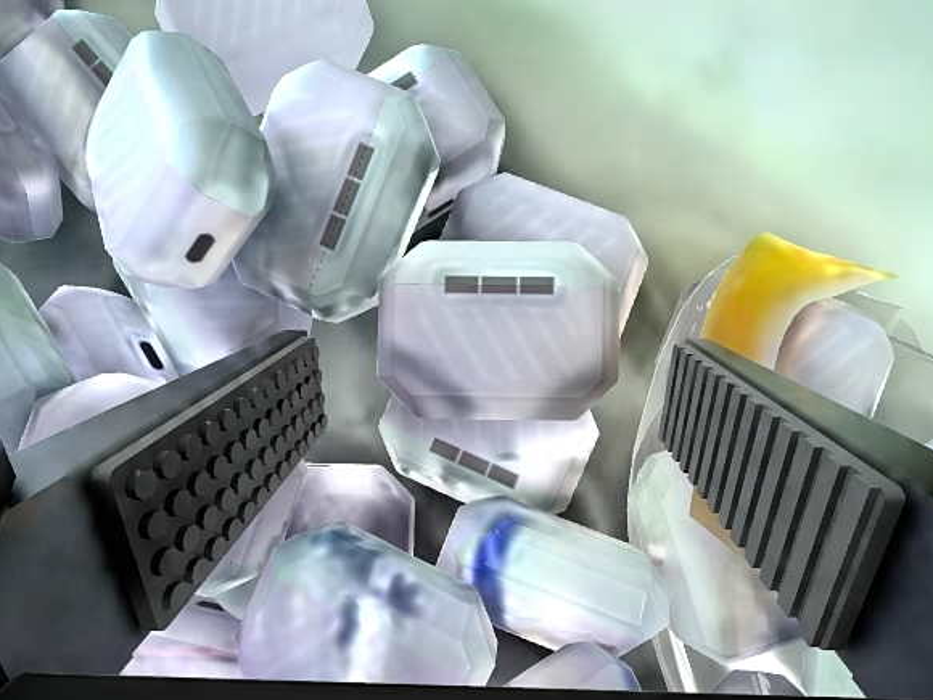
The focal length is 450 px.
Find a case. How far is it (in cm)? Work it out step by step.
Pixel: (464, 361)
Edges: (378, 331), (618, 331)
Apparent size = 618 − 378 = 240 px
Real size ≈ 5.7 cm
Distance = focal length × real size / apparent size = 450 × 5.7 / 240 = 10.7 cm
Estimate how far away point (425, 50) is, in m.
0.125
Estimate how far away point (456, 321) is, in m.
0.103
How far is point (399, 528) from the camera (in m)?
0.125
